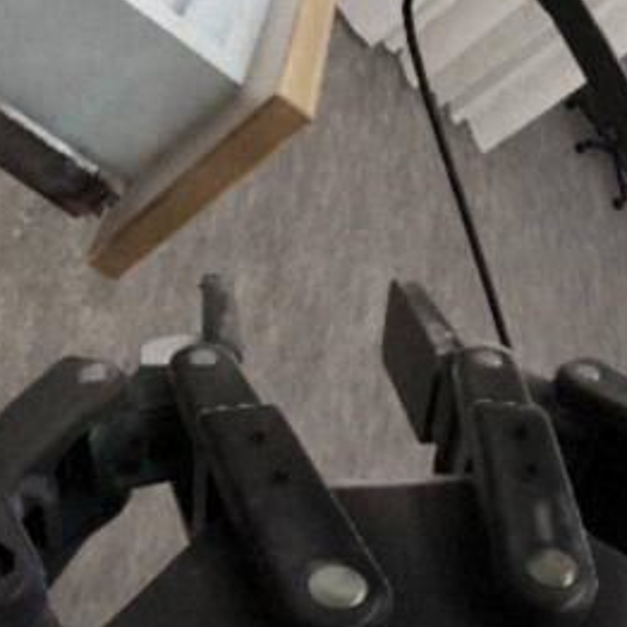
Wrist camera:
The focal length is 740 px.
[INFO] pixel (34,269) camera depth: 110.7 centimeters.
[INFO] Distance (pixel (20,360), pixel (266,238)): 63.5 centimeters.
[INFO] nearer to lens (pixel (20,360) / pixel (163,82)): Pixel (163,82).
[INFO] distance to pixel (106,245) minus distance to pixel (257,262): -114.1 centimeters.
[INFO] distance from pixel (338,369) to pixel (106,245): 121.2 centimeters.
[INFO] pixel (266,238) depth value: 152.2 centimeters.
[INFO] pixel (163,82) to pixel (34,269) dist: 89.9 centimeters.
